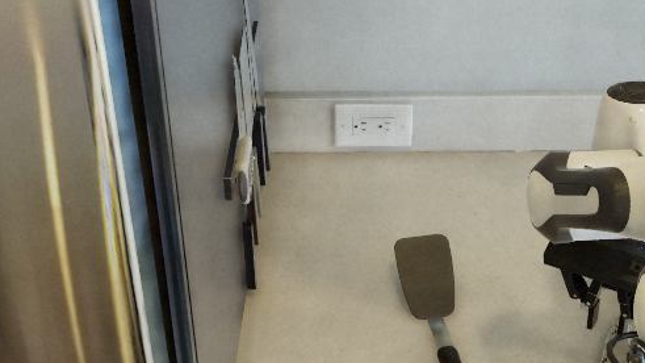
I want to know how far the dark spatula at (431, 283) is from point (276, 275).
(a) 0.7 feet
(b) 0.3 feet
(c) 0.4 feet
Answer:
a
In three-dimensional space, how far apart are point (386, 124) and point (287, 196)?
(a) 2.5 feet
(b) 0.7 feet
(c) 5.0 feet
(d) 1.3 feet
Answer:
b
Is the dark spatula at (431, 283) less than 8 feet out from the lens?
(a) Yes
(b) No
Answer:
a
Compute the norm of the vector from point (531, 66) to point (150, 38).
(a) 14.6 feet
(b) 8.9 feet
(c) 3.3 feet
(d) 5.4 feet
Answer:
c
What's the depth of point (258, 149) in this frame?
(a) 9.8 feet
(b) 2.4 feet
(c) 3.8 feet
(d) 6.1 feet
Answer:
d
